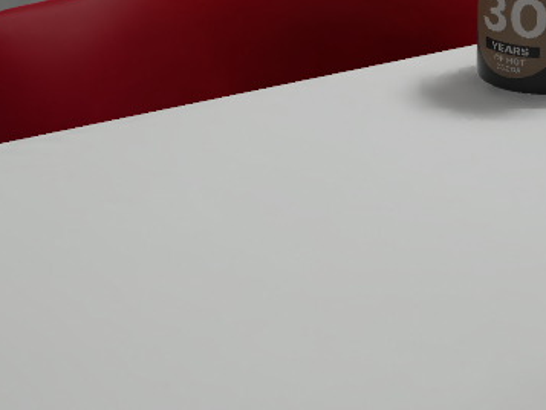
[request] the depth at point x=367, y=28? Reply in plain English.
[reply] Point x=367, y=28 appears at a camera distance of 5.5 ft.
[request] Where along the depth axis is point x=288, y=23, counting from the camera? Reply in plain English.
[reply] The camera sees point x=288, y=23 at a depth of 5.4 ft.
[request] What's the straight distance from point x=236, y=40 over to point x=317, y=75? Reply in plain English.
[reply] distance from point x=236, y=40 to point x=317, y=75 is roughly 0.2 ft
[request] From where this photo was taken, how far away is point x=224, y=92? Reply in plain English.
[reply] From where the picture was taken, point x=224, y=92 is about 5.4 ft away.
